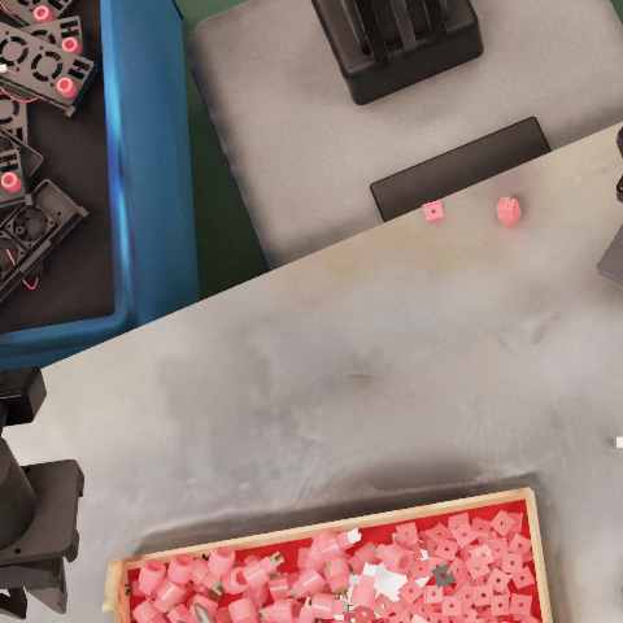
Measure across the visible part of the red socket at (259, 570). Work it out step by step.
Real size ≈ 3.1 cm
Endpoints: (246, 580), (281, 556)
Apparent size = √((281 - 246)² + (580 - 556)²) = 42 px
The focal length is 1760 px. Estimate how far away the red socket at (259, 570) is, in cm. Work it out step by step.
Distance = focal length · real size / apparent size = 1760 · 3.1 / 42 = 129.9 cm
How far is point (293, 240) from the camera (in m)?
1.941
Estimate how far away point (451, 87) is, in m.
1.971
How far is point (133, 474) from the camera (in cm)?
130.8
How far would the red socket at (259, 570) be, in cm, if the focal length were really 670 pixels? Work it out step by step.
Distance = focal length · real size / apparent size = 670 · 3.1 / 42 = 49.5 cm
